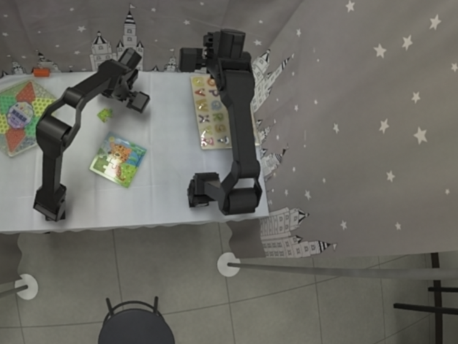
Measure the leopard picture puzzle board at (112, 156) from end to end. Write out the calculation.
Real size ≈ 14.4 cm
Opposite edges: (98, 149), (137, 169)
Apparent size = √((137 - 98)² + (169 - 149)²) = 44 px
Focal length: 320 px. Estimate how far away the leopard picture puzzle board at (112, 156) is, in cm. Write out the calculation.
Distance from the camera = focal length × real size / apparent size = 320 × 14.4 / 44 = 104.7 cm
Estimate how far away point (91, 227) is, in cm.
93.2
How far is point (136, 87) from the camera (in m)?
1.056
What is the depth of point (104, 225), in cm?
94.1
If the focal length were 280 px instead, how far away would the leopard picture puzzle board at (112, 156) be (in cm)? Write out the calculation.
Distance from the camera = focal length × real size / apparent size = 280 × 14.4 / 44 = 91.6 cm
